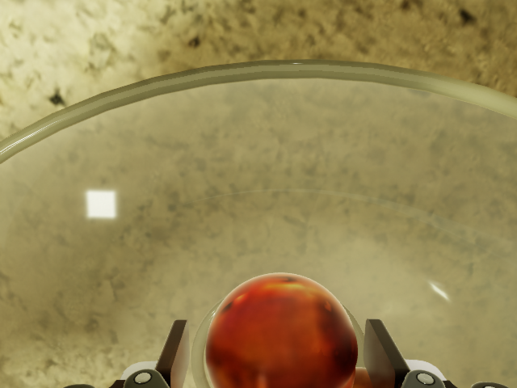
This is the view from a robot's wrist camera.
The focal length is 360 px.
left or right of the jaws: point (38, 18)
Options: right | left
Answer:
left
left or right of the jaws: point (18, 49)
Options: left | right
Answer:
left
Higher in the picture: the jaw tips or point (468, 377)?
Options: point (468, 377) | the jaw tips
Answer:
the jaw tips
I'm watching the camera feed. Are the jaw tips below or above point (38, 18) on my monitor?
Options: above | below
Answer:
below
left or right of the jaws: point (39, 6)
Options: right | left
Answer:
left
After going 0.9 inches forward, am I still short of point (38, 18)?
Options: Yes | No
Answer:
Yes
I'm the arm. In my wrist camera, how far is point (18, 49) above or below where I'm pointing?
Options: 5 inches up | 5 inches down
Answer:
5 inches up
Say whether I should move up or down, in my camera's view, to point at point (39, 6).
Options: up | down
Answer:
up
